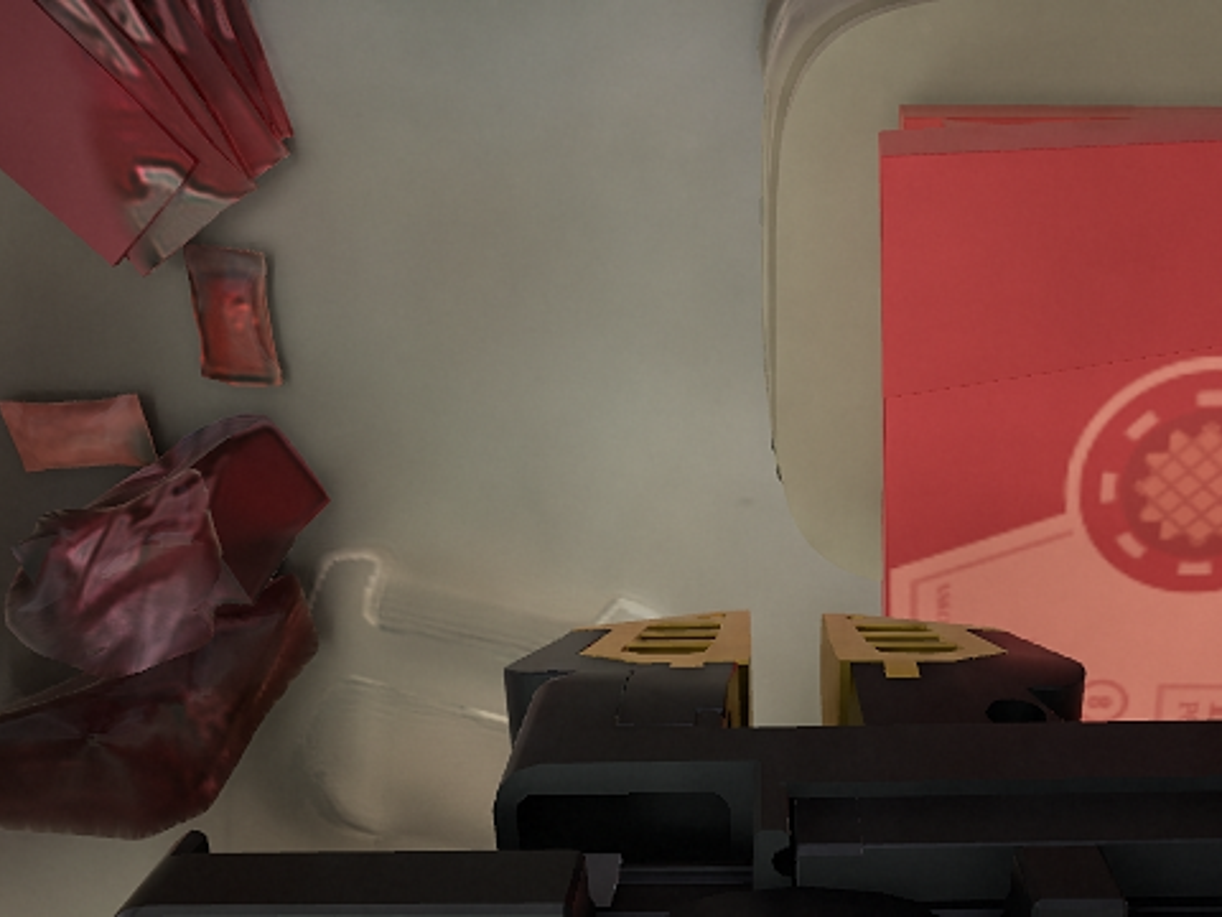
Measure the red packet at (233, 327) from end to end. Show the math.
Real size ≈ 9.9 cm
Endpoints: (222, 247), (242, 386)
Size in pixels = √((242 − 222)² + (386 − 247)²) = 140 px
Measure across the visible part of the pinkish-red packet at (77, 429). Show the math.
Real size ≈ 4.7 cm
Endpoints: (76, 402), (79, 465)
Size in pixels = √((79 − 76)² + (465 − 402)²) = 63 px
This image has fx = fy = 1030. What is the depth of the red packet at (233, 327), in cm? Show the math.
Depth = focal length × real size ÷ size in pixels = 1030 × 9.9 ÷ 140 = 72.8 cm
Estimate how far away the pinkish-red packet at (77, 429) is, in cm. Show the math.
Depth = focal length × real size ÷ size in pixels = 1030 × 4.7 ÷ 63 = 76.8 cm
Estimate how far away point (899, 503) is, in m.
0.23
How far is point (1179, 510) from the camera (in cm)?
22.5
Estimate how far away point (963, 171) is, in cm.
20.1
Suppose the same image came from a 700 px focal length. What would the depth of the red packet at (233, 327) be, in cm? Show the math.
Depth = focal length × real size ÷ size in pixels = 700 × 9.9 ÷ 140 = 49.5 cm
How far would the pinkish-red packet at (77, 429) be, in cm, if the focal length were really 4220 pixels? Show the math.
Depth = focal length × real size ÷ size in pixels = 4220 × 4.7 ÷ 63 = 314.8 cm
